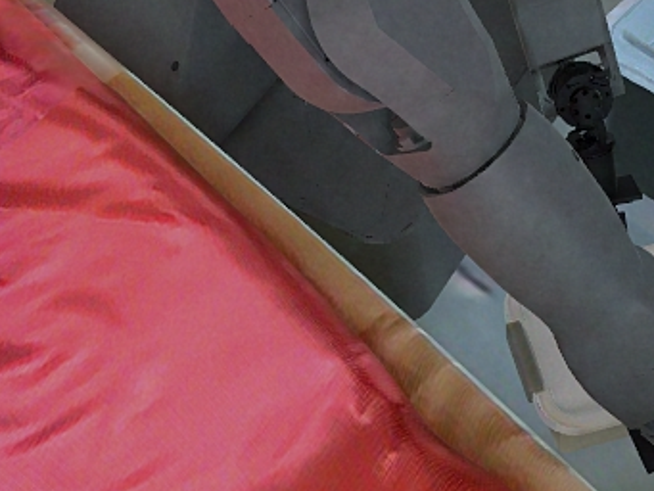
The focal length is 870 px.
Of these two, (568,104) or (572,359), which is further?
(568,104)

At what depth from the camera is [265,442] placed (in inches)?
22.60

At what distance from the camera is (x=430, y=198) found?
23.06 inches

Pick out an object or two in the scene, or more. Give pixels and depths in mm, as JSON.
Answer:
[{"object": "small white lidded box", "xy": [514, 328], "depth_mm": 966}]

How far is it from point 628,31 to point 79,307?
74.8cm

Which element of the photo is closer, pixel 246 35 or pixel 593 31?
pixel 246 35

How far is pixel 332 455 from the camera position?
1.820ft

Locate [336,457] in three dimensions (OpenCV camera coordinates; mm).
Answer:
(6, 136, 553)

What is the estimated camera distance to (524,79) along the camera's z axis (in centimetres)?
107.0

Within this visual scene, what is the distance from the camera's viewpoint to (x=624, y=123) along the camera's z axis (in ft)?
3.699

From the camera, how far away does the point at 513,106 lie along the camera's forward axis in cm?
56.1

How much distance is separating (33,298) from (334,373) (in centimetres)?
24.6

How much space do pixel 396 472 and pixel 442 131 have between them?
0.704 feet

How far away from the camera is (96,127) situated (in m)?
0.761

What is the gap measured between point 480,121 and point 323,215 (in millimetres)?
468

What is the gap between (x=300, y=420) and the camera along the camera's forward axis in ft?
1.889

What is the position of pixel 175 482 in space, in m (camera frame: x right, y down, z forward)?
(-0.098, 0.154, 0.572)

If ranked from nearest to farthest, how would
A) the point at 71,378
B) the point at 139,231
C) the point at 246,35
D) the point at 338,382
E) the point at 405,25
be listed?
the point at 405,25
the point at 246,35
the point at 338,382
the point at 71,378
the point at 139,231
